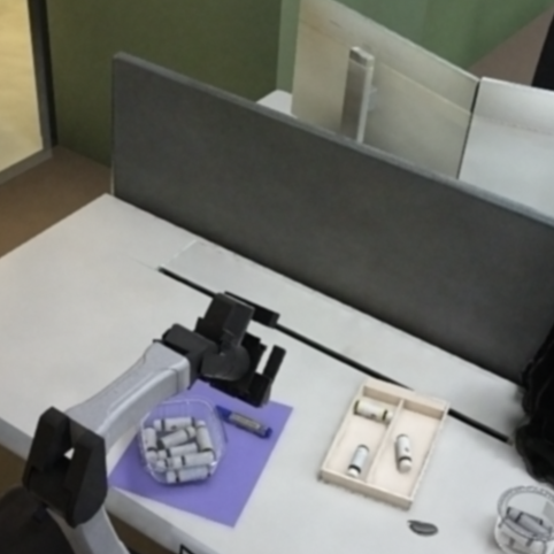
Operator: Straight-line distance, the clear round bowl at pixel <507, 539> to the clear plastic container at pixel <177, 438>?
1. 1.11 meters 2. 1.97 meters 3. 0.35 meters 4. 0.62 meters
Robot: 4
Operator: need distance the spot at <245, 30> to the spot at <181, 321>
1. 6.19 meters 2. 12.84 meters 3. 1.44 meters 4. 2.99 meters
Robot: 3
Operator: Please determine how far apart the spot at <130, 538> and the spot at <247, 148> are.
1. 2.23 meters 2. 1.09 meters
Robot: 2
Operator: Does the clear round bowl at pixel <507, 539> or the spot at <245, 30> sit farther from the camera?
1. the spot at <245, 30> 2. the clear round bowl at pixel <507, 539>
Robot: 1
